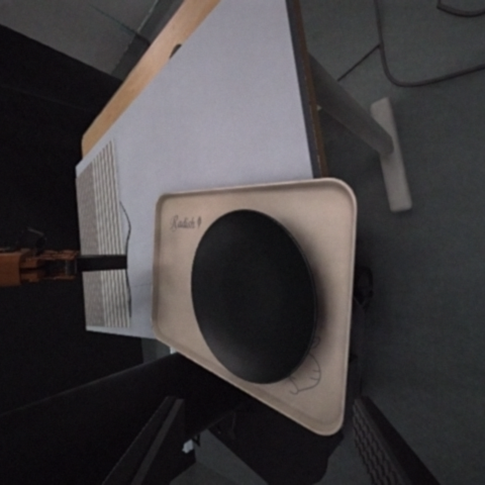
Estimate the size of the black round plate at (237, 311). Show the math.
Physical span: about 20.4 cm
Opposite edges: (254, 210), (254, 382)
Span in the image = 382 - 210 = 172 px
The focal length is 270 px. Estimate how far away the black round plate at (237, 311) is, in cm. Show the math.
Depth = focal length * physical span / span in the image = 270 * 20.4 / 172 = 32.0 cm
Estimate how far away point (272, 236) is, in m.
0.30
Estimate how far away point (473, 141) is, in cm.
68.6
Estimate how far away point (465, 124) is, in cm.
69.6
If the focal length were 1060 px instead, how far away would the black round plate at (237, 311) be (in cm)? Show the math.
Depth = focal length * physical span / span in the image = 1060 * 20.4 / 172 = 125.7 cm
